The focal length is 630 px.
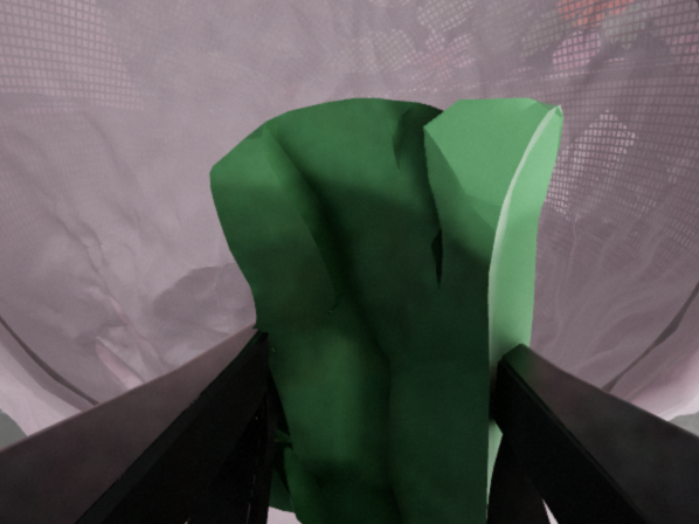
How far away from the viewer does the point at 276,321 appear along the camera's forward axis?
0.10 meters

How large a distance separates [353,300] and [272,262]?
1.4cm

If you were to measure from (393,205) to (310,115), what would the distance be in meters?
0.02

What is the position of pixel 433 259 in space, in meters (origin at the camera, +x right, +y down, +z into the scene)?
(0.011, 0.000, 0.082)

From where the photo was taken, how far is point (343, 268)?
99 mm

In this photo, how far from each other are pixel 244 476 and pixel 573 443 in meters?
0.06

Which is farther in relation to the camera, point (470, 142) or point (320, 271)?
point (320, 271)

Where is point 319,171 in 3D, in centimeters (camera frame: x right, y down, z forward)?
(-0.4, -1.3, 9.4)

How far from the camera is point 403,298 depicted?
0.09 m

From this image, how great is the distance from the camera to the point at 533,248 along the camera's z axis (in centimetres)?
8.5

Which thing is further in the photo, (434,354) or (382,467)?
(382,467)

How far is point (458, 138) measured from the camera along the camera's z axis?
0.229 ft

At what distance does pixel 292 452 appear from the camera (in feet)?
0.36

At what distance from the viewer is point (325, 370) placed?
0.332ft

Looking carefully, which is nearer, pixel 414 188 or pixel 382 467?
pixel 414 188

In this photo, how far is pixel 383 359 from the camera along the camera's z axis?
101 millimetres
